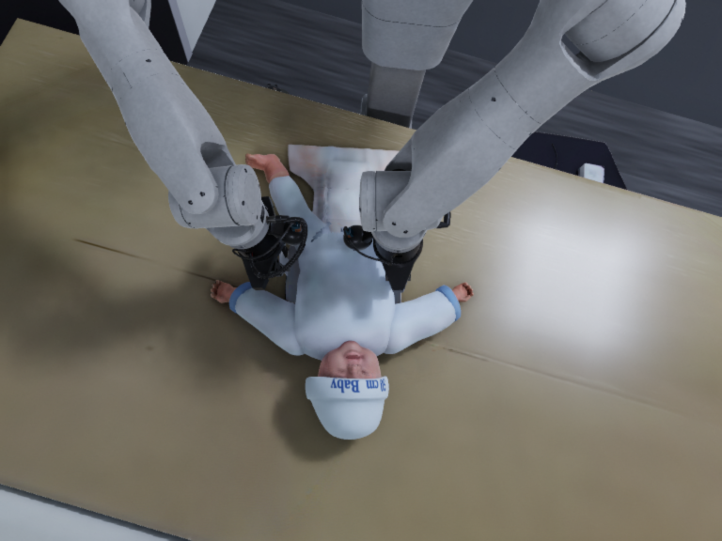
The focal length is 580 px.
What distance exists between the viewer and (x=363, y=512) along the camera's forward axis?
92.6 cm

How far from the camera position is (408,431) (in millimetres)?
971

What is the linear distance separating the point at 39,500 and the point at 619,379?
0.989 metres

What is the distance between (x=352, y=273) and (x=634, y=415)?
0.556m

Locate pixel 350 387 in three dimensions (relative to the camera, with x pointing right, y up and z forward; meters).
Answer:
(-0.016, -0.175, 0.864)

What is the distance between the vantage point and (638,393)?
1021 millimetres

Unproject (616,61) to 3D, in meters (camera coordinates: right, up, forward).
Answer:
(0.256, 0.210, 0.578)

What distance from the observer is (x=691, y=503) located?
3.181 ft

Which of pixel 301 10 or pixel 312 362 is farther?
pixel 301 10

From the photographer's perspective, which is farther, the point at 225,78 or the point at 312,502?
the point at 225,78

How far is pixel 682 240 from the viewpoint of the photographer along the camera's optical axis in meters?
1.121

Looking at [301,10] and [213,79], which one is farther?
[301,10]

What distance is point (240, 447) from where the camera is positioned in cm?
94.2

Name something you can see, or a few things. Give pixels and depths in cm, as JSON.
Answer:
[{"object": "baby doll", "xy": [338, 319], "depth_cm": 91.8}]

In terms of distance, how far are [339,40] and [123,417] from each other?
1631 mm

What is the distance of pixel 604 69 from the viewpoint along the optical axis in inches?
23.08

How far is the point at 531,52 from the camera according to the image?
583 mm

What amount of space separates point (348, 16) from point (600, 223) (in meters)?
1.441
